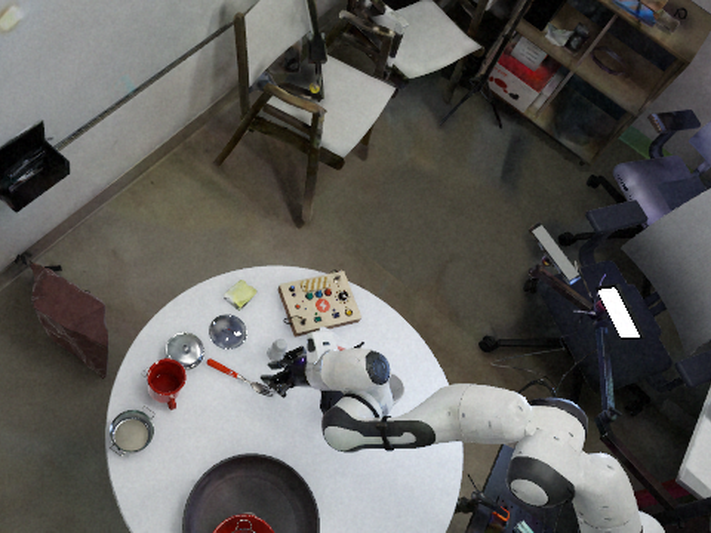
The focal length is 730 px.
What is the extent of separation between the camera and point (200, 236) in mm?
2845

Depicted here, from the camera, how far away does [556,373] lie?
3.035m

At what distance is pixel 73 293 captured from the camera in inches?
87.72

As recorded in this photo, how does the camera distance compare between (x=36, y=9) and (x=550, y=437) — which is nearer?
(x=550, y=437)

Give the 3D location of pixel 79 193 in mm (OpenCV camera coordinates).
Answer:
(-980, -260, 2552)

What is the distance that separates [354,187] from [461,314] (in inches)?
28.12

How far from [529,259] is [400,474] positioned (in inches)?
65.62

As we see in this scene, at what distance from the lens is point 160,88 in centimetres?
255.7

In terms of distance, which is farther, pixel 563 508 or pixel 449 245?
pixel 449 245

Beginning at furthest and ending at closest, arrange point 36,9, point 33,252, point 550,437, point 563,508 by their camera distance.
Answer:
point 33,252, point 563,508, point 36,9, point 550,437

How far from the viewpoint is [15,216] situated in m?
2.283

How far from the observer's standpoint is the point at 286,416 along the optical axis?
1.835 meters

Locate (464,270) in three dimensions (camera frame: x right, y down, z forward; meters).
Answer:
(0.464, 0.016, 3.148)

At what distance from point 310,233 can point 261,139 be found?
49.3 centimetres

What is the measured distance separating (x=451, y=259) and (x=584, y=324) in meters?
0.689

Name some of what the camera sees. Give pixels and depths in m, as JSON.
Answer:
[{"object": "armchair", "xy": [338, 117], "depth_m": 2.843}, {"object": "wooden busy board", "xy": [311, 304], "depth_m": 1.976}, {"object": "round metal cookware", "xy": [190, 353], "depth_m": 1.801}, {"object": "round metal container", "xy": [129, 424], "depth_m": 1.708}]

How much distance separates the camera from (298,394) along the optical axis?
1.873m

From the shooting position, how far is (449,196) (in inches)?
130.77
